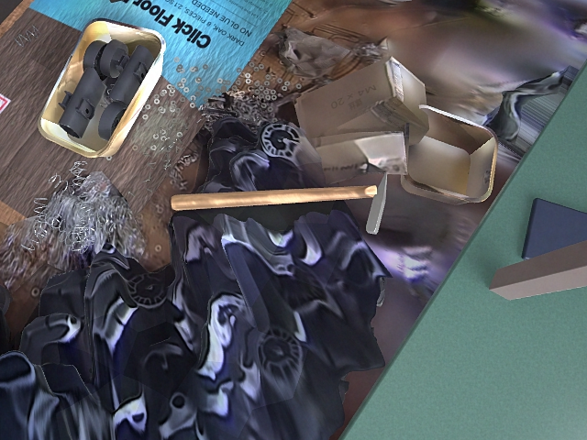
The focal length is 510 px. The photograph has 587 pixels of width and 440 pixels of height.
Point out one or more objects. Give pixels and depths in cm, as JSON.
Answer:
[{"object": "cardboard box", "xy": [363, 123], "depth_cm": 81.6}]

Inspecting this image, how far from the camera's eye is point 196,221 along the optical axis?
757 mm

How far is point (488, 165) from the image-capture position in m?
0.815

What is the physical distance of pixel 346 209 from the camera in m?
0.793

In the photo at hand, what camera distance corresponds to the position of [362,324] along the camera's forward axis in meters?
0.764

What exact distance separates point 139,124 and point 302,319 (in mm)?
430

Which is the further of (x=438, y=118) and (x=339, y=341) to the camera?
(x=438, y=118)

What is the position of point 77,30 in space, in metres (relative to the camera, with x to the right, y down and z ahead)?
(-0.381, -0.334, 0.909)

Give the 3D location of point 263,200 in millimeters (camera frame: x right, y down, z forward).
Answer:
(-44, -29, 764)

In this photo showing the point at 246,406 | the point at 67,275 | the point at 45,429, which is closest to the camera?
the point at 45,429

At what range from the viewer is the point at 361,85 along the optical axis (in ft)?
2.711

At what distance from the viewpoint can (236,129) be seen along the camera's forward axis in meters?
0.837

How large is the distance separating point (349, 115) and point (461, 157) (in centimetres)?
21.6

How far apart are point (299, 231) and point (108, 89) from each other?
1.334ft

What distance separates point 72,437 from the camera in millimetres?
690

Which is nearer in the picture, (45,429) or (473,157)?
(45,429)

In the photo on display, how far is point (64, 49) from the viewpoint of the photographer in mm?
899

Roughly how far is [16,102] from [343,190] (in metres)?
0.574
